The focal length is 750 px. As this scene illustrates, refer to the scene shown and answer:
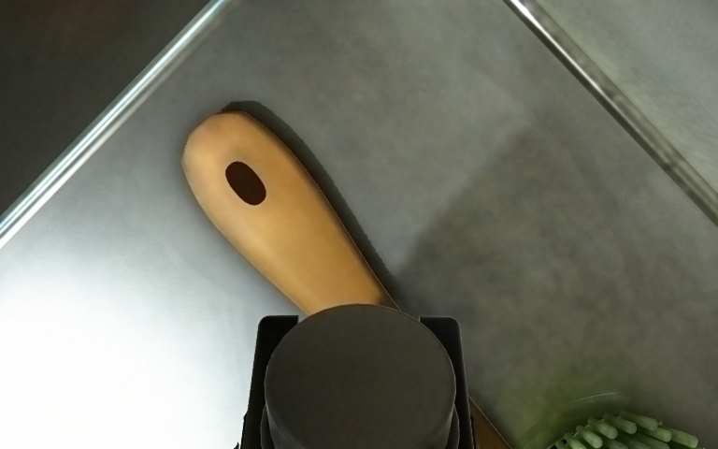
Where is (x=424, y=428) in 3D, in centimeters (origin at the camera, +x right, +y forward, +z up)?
(0.8, 9.2, -2.5)

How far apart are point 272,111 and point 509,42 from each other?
0.092m

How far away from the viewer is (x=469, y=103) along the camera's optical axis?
28.3 centimetres

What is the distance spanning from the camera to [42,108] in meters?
0.231

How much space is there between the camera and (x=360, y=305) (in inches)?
4.17

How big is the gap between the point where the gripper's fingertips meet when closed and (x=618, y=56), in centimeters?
16.1

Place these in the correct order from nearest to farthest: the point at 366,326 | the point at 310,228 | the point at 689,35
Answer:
the point at 366,326 < the point at 689,35 < the point at 310,228

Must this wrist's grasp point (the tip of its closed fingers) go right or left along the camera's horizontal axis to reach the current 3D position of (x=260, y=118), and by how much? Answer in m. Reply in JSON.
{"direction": "left", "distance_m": 0.037}

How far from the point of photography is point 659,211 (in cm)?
28.4

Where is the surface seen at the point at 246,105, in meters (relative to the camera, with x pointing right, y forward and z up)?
(-0.042, 0.283, 0.045)

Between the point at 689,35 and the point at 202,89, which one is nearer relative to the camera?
the point at 689,35

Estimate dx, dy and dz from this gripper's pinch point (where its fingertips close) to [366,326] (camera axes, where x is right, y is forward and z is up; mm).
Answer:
(1, -32, 9)

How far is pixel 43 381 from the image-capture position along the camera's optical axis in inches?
11.64

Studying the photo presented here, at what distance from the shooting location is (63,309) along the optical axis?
0.292m

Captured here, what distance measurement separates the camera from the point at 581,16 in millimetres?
246

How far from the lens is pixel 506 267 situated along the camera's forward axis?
291 mm

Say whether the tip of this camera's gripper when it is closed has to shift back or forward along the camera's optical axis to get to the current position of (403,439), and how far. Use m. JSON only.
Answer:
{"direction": "back", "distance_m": 0.044}

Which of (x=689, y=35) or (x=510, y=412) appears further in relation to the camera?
(x=510, y=412)

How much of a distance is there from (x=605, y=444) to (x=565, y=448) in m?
0.014

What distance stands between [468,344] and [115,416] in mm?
142

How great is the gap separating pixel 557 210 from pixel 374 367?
20.4cm

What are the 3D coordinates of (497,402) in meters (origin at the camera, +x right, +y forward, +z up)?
(0.055, 0.297, -0.070)

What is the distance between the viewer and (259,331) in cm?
12.5

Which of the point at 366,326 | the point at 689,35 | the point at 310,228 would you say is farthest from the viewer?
the point at 310,228

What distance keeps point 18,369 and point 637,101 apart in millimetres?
254

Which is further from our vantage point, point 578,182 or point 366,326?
point 578,182

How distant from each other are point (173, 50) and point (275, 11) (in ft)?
0.132
